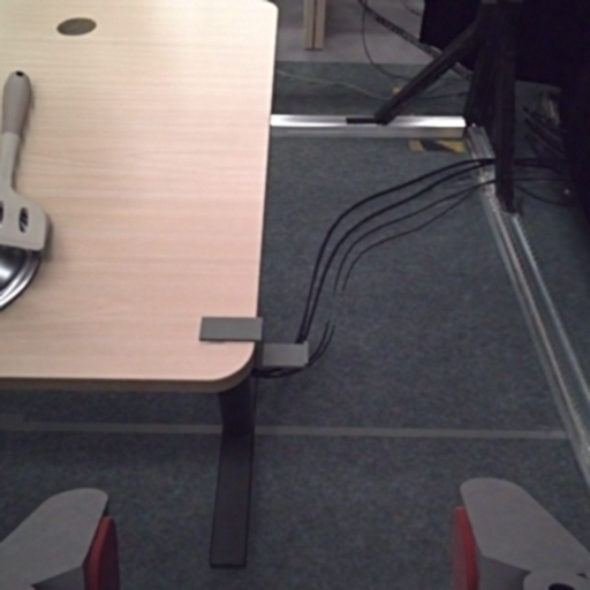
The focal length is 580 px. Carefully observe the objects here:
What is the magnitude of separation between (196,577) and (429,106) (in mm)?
1511

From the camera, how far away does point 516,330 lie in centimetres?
127.1

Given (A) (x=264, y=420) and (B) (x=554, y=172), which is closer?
(A) (x=264, y=420)

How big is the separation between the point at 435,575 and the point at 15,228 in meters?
0.842

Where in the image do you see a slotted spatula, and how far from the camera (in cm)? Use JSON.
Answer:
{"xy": [14, 115], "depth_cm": 57.4}

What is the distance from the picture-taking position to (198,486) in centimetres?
103.6

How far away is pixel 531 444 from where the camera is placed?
1.097m

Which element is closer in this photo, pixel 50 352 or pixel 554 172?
pixel 50 352

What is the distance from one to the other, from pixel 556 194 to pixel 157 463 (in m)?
1.237

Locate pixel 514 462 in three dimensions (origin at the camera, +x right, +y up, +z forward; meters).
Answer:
(0.408, -0.312, 1.073)

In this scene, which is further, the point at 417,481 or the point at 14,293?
the point at 417,481

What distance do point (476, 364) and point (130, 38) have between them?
2.946 ft

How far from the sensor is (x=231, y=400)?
0.954m

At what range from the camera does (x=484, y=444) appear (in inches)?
43.15

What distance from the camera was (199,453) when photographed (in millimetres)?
1077

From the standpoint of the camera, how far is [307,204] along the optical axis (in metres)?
1.530

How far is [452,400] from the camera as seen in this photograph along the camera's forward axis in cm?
115.6

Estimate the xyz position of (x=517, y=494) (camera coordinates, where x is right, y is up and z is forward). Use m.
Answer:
(0.066, -0.059, 0.170)
